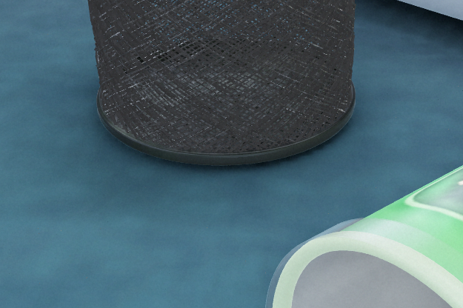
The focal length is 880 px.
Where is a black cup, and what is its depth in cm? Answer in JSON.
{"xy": [215, 124], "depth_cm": 25.7}
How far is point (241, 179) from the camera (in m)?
0.259
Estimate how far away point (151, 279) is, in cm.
21.8
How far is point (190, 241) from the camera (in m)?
0.232
